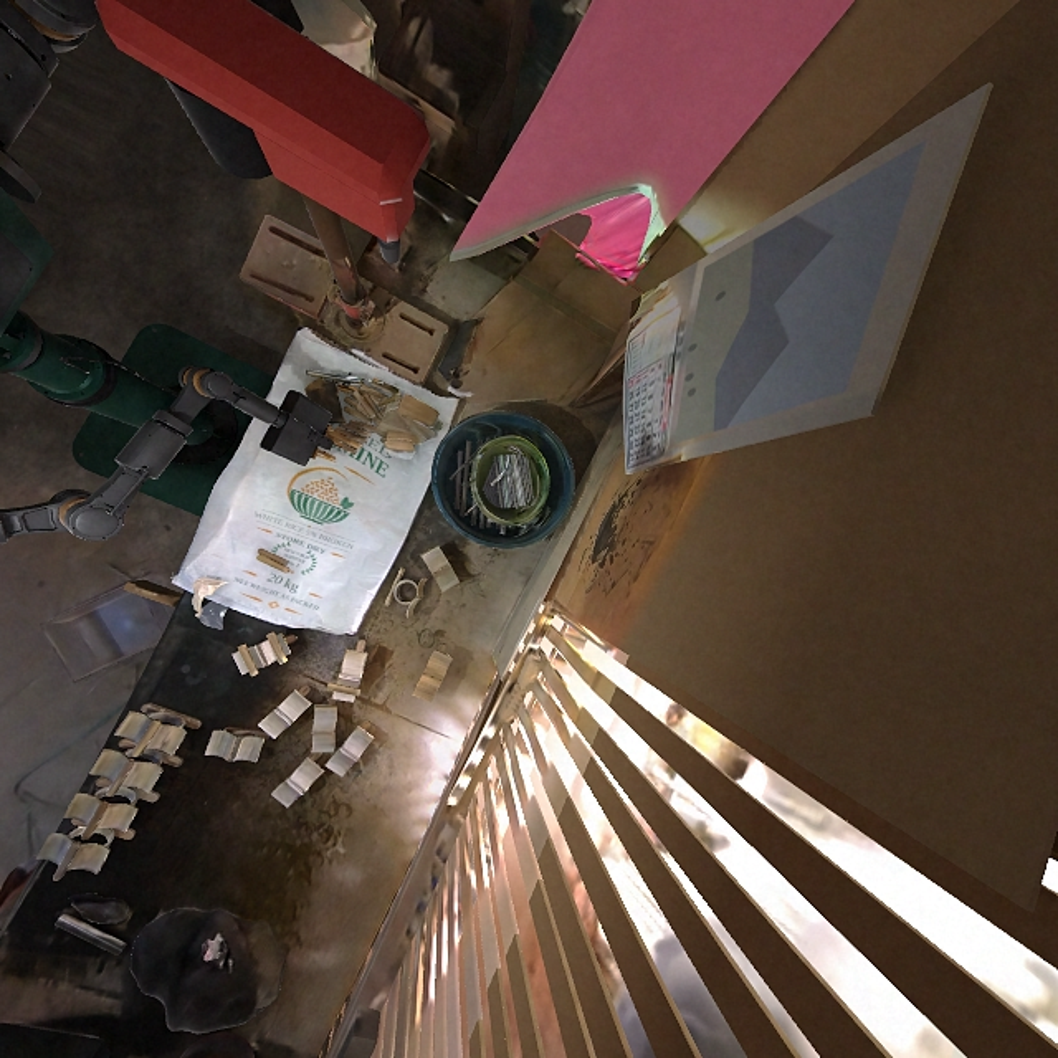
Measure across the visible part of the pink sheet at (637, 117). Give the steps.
Real size ≈ 32.4 cm
Opposite edges: (562, 57), (709, 176)
Size in pixels = √((709 − 562)² + (176 − 57)²) = 189 px
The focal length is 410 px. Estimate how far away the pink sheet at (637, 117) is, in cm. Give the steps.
Depth = focal length × real size ÷ size in pixels = 410 × 32.4 ÷ 189 = 70.3 cm
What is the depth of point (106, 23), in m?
0.428
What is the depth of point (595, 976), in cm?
41.2
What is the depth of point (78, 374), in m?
0.819
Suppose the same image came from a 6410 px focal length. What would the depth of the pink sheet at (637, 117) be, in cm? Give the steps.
Depth = focal length × real size ÷ size in pixels = 6410 × 32.4 ÷ 189 = 1098.9 cm
